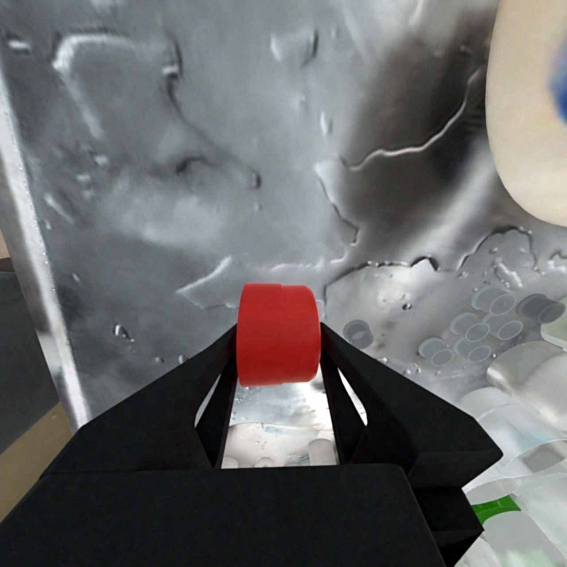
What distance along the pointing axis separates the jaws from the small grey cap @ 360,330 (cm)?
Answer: 1.7 centimeters.
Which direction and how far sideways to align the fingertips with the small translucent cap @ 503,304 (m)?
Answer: 0.175 meters right.
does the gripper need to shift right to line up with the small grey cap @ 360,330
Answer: Yes.
